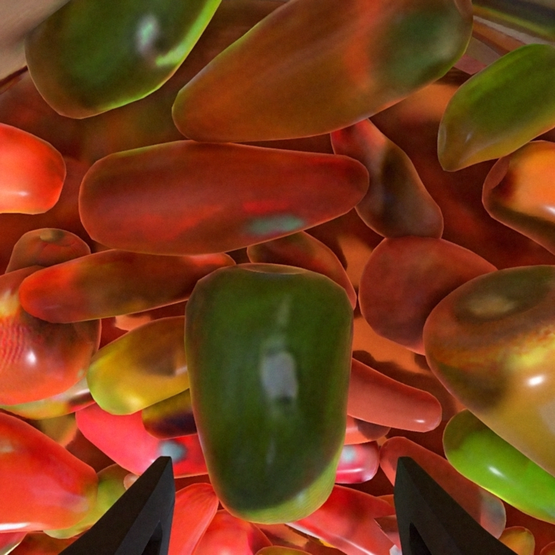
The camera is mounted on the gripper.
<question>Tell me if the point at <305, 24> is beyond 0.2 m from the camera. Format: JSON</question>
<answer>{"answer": false}</answer>
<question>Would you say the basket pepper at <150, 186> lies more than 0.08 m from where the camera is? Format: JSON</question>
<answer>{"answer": true}</answer>
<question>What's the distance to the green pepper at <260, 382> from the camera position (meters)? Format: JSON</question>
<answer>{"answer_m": 0.112}</answer>
